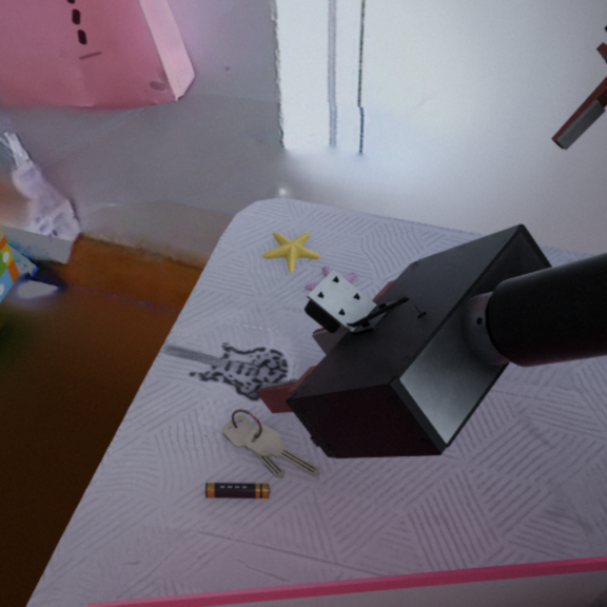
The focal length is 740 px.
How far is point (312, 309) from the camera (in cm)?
44.5
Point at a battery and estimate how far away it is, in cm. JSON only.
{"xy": [232, 491], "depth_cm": 50.2}
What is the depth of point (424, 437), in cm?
34.7
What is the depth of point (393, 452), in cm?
37.2
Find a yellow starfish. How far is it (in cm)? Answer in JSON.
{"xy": [285, 250], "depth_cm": 65.1}
